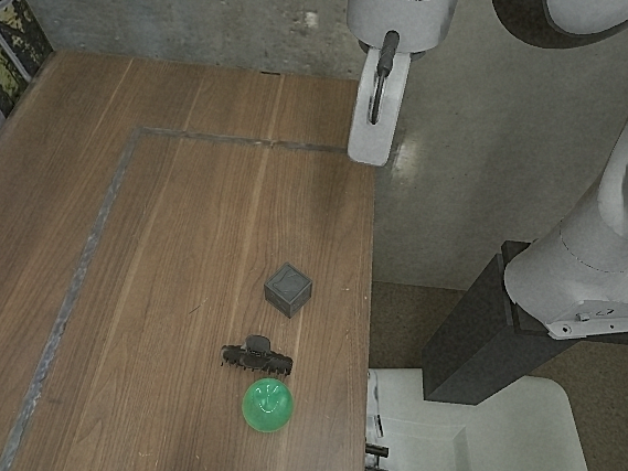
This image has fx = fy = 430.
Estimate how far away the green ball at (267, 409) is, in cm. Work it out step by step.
Real size ≈ 6.9 cm
Edge pixels: (267, 378), (267, 432)
Apparent size = 432 - 378 = 54 px
Depth = focal length * real size / apparent size = 430 * 6.9 / 54 = 54.9 cm
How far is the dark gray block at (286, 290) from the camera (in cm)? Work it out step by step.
Real size ≈ 7.2 cm
Edge pixels: (273, 305), (303, 273)
Apparent size = sqrt((303 - 273)^2 + (305 - 273)^2) = 44 px
Depth = focal length * real size / apparent size = 430 * 7.2 / 44 = 70.4 cm
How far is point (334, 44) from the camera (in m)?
0.92
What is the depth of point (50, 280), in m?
0.69
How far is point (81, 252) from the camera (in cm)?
71.8
